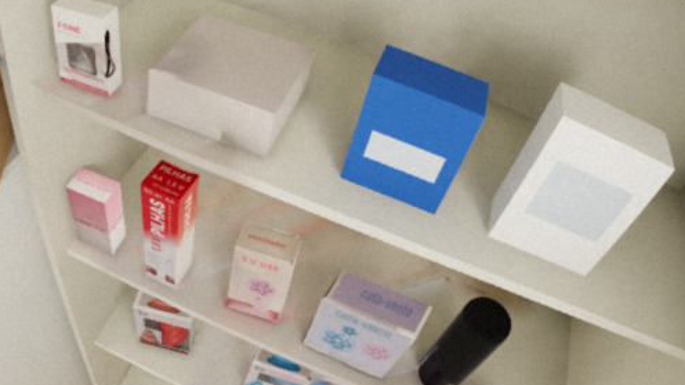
Which would the camera see as farther away: the plain white box at pixel 185,84 or the small pink box at pixel 89,195?
A) the small pink box
B) the plain white box
=> A)
Depth reading at the black cylinder?
A) 39.9 cm
B) 68.7 cm
=> B)
Depth comparison between the tall red battery box at pixel 162,261 and the earphone box at pixel 89,29: which is farther?
A) the earphone box
B) the tall red battery box
=> B)
What's the plain white box at pixel 185,84's width?
A) 15.7 cm
B) 52.7 cm
C) 28.8 cm
=> A)
